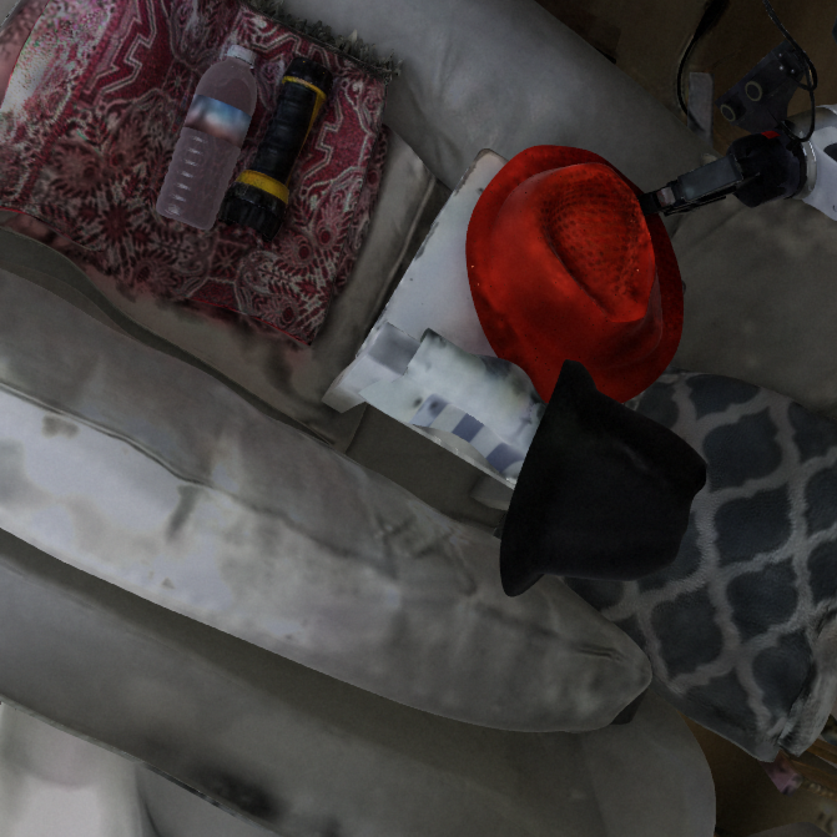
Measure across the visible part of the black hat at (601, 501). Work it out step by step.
Real size: about 13.6 cm
Endpoints: (521, 470), (684, 534)
Size in pixels = sqrt((684 - 521)^2 + (534 - 470)^2) = 175 px
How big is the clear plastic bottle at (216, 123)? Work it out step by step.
Real size: about 18.4 cm
Endpoints: (182, 221), (239, 59)
Size in pixels = sqrt((239 - 182)^2 + (221 - 59)^2) = 172 px
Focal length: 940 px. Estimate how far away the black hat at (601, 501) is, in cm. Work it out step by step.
Distance = focal length * real size / size in pixels = 940 * 13.6 / 175 = 73.1 cm
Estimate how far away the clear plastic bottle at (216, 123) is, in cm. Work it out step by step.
Distance = focal length * real size / size in pixels = 940 * 18.4 / 172 = 100.6 cm
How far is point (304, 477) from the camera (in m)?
0.87
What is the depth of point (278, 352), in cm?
107.2
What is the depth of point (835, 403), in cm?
113.1
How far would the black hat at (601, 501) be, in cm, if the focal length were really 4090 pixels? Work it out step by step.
Distance = focal length * real size / size in pixels = 4090 * 13.6 / 175 = 317.9 cm
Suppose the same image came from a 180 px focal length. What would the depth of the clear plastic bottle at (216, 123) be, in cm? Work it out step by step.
Distance = focal length * real size / size in pixels = 180 * 18.4 / 172 = 19.3 cm
